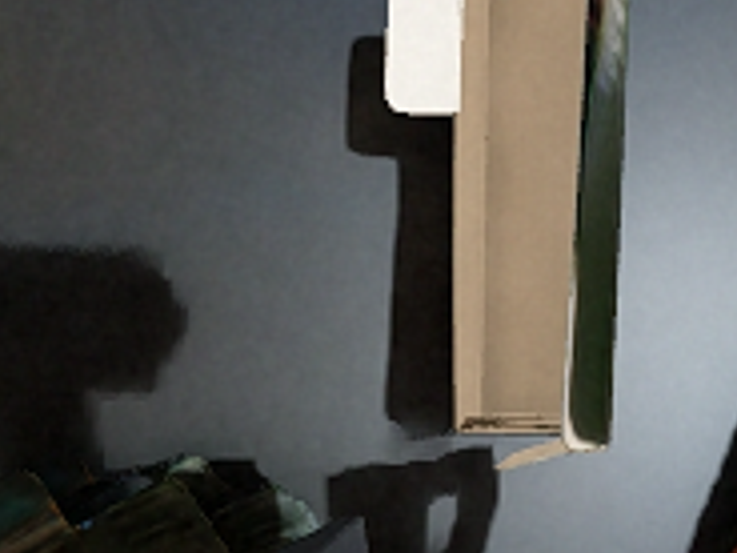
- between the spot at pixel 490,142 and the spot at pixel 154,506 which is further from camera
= spot at pixel 490,142
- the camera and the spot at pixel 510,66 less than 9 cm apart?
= No
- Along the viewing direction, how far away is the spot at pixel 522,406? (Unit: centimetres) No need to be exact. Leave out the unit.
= 20
